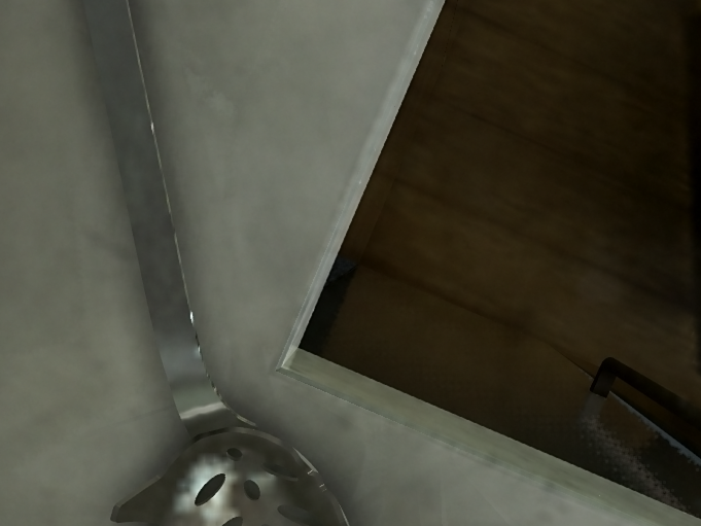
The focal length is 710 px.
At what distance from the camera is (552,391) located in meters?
0.49

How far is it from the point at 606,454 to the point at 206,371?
0.25 metres

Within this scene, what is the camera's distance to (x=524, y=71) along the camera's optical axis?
3.554 feet

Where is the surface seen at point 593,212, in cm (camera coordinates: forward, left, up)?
(108.6, -37.7, 7.8)

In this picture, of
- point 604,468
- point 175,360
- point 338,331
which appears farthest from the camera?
point 338,331

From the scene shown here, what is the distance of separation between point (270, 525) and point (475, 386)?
20.4cm

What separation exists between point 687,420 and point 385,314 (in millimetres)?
223

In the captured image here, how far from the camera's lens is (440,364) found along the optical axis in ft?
1.34

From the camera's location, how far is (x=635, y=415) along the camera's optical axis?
21.99 inches

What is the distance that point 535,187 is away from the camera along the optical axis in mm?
1090

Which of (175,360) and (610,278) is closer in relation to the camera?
(175,360)

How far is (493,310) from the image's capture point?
1.10 meters

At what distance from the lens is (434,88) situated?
1093mm

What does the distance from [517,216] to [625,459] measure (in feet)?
2.53

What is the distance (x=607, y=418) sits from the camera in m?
0.47

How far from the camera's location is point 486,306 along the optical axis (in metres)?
1.10

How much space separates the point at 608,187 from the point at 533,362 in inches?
21.38

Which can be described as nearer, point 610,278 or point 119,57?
point 119,57

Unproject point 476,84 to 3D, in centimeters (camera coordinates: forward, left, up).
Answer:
(108.9, -19.3, 27.1)

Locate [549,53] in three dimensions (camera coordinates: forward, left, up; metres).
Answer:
(1.080, -0.303, 0.319)

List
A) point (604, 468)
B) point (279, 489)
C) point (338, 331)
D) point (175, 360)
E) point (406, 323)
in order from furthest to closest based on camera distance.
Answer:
point (406, 323) → point (338, 331) → point (604, 468) → point (279, 489) → point (175, 360)

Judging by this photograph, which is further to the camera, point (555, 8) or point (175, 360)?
point (555, 8)

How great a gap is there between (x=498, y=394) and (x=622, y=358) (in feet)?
2.58
